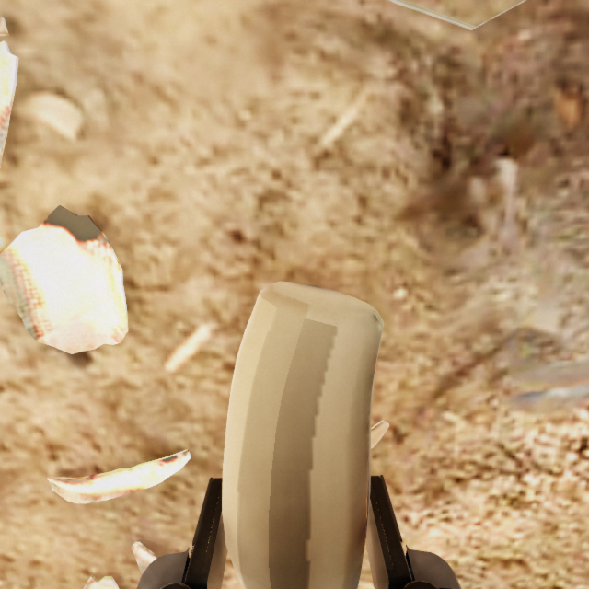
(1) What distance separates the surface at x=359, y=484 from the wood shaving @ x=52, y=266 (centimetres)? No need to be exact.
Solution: 12
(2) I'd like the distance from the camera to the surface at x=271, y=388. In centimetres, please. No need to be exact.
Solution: 9
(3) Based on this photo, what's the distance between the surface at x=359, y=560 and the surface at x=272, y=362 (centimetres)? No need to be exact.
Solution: 7
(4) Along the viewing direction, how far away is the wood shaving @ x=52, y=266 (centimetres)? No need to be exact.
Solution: 12
